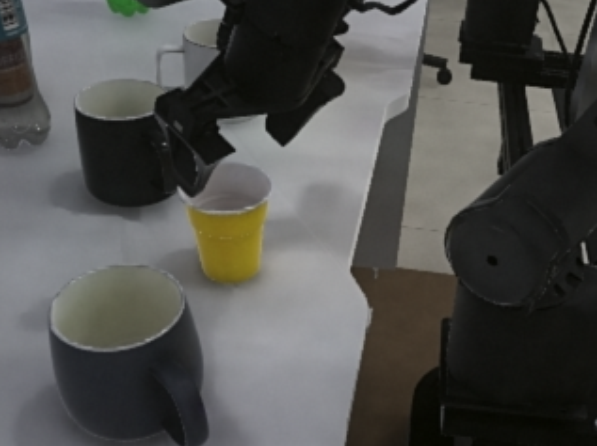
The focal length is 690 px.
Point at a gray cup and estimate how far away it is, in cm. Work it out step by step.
Position in the image: (117, 377)
Edges: (119, 263), (133, 440)
Size in pixels = sqrt((133 - 119)^2 + (440 - 263)^2) = 178 px
True size ≈ 11.4 cm
Depth = focal length * true size / size in pixels = 690 * 11.4 / 178 = 44.2 cm
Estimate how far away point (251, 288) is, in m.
0.572
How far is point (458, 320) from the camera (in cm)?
42.6
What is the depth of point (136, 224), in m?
0.625
